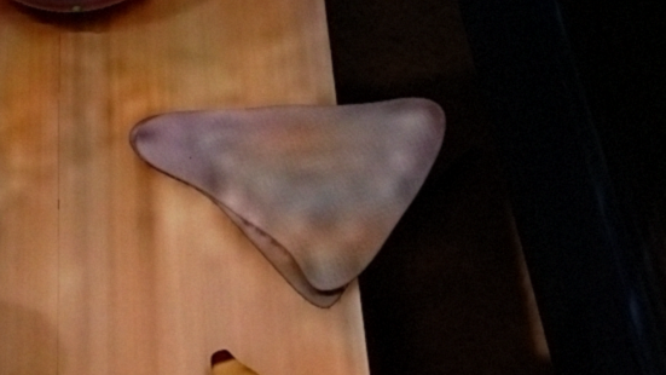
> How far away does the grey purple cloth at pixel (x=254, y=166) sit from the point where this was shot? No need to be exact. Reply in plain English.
From the viewpoint of this photo, the grey purple cloth at pixel (x=254, y=166) is 0.93 m away.
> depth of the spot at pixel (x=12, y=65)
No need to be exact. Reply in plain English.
Along the camera's viewing axis, the spot at pixel (x=12, y=65) is 0.98 m out.
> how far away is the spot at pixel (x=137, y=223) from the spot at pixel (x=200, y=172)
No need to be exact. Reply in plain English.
The spot at pixel (x=200, y=172) and the spot at pixel (x=137, y=223) are 0.04 m apart.
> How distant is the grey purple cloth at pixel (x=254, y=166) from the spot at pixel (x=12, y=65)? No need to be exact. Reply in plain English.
The 3D distance between the spot at pixel (x=12, y=65) and the grey purple cloth at pixel (x=254, y=166) comes to 0.15 m.
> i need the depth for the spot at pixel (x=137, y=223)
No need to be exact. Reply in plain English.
Along the camera's viewing axis, the spot at pixel (x=137, y=223) is 0.91 m out.
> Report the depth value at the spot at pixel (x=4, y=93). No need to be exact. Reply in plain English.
Measured from the camera, the spot at pixel (x=4, y=93) is 0.97 m away.
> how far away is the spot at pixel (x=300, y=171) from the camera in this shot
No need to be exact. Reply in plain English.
The camera sees the spot at pixel (x=300, y=171) at a depth of 0.92 m.
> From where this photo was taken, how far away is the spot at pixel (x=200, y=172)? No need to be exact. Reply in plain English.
The distance from the camera to the spot at pixel (x=200, y=172) comes out to 0.93 m.
